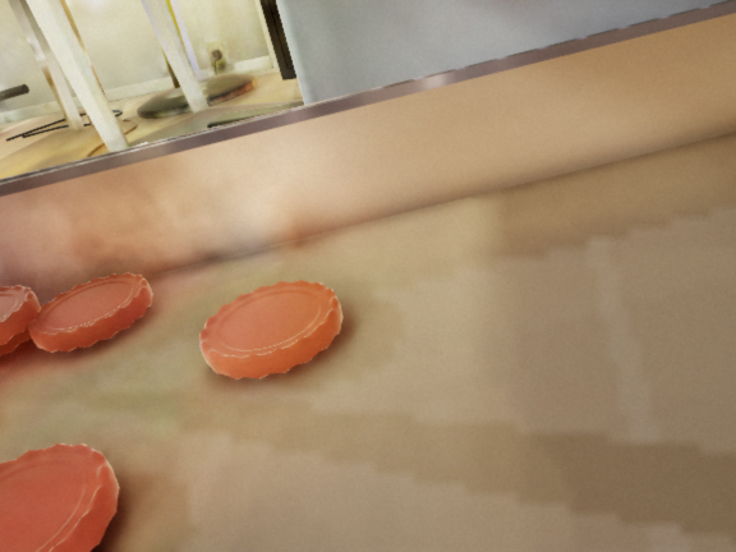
| front-most of the point at (475, 93), the point at (413, 520) | the point at (413, 520) |
| the point at (348, 406) depth | 11.3 cm |
| the point at (44, 295) depth | 18.9 cm |
